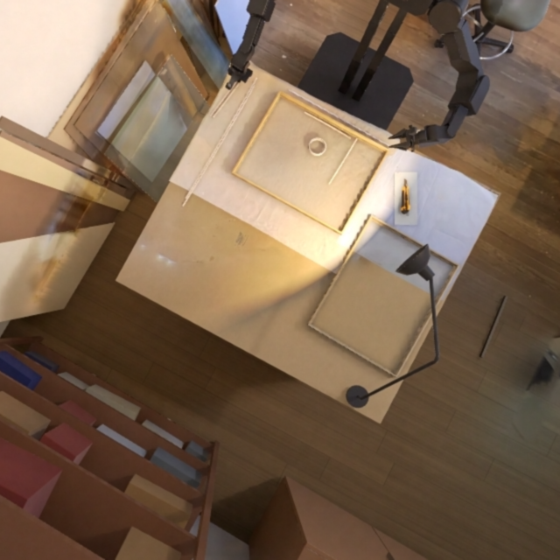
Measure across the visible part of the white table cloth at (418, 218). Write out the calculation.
Actual span ≈ 54.8 cm
Edge pixels: (367, 190), (471, 247)
Apparent span = sqrt((471 - 367)^2 + (247 - 190)^2) = 119 px
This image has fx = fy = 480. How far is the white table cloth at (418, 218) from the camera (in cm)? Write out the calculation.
Distance = focal length * actual span / apparent span = 480 * 54.8 / 119 = 221.0 cm
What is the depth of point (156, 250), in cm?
226.8
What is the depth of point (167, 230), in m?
2.275
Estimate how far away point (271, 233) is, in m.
2.263
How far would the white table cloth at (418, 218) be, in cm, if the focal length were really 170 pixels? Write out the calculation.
Distance = focal length * actual span / apparent span = 170 * 54.8 / 119 = 78.3 cm
